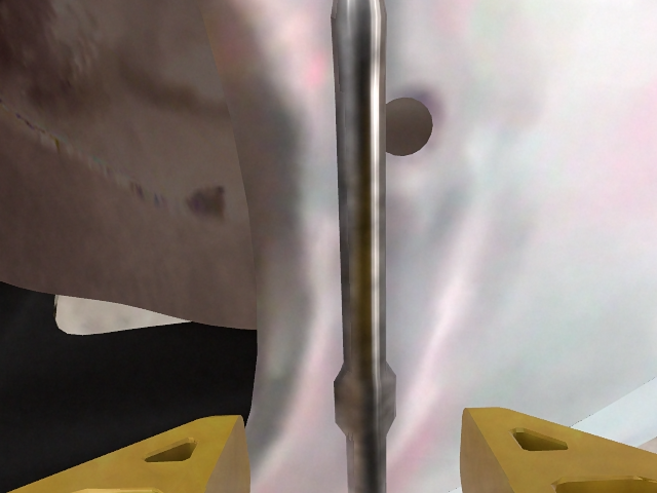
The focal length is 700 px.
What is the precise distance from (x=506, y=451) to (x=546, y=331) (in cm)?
4.0

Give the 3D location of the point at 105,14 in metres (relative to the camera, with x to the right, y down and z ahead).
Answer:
(-0.086, -0.089, 0.270)

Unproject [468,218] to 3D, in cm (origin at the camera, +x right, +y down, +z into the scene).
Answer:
(2.1, -0.4, 10.5)

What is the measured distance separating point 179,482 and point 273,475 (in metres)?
0.054

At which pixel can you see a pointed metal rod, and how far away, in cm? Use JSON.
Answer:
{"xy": [361, 62], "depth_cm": 8.8}

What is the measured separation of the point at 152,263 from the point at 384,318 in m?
0.207

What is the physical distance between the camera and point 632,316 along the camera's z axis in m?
0.115

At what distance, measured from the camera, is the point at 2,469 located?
9.73 inches

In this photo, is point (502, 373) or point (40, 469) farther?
point (40, 469)

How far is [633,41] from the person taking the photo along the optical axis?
96 mm

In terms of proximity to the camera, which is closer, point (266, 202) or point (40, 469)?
point (266, 202)

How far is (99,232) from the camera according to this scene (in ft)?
1.078

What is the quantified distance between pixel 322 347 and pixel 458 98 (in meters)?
0.045

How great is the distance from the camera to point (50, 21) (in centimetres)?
30.1

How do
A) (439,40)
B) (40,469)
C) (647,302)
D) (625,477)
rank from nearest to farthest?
(625,477), (439,40), (647,302), (40,469)

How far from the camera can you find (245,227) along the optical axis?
0.257m

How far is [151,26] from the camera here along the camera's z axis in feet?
0.842

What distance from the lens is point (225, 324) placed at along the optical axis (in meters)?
0.261
